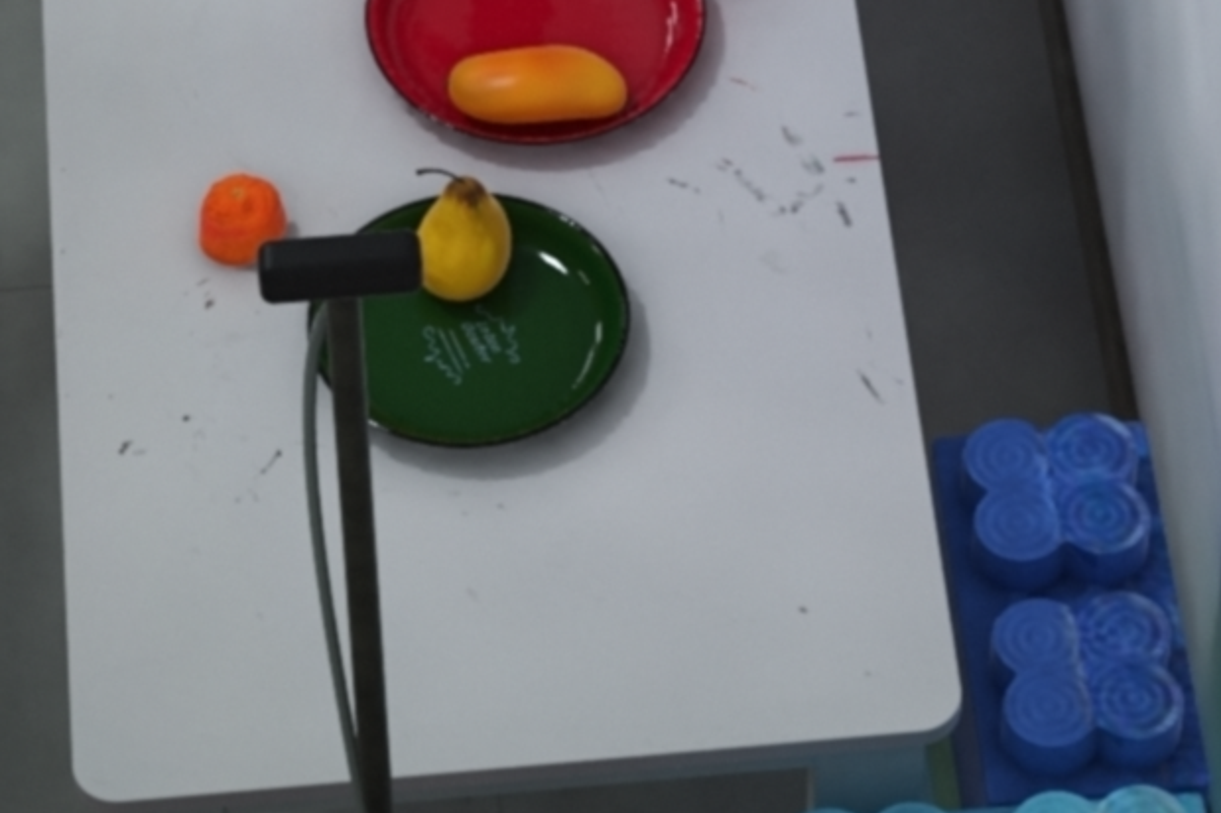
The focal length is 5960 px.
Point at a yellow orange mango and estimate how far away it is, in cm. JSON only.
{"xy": [514, 75], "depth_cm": 431.3}
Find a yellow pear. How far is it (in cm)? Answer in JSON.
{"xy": [459, 266], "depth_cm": 420.0}
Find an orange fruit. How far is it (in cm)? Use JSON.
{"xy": [237, 203], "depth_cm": 423.4}
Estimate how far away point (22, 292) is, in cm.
495.9
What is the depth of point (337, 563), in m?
4.094
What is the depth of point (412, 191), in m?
4.308
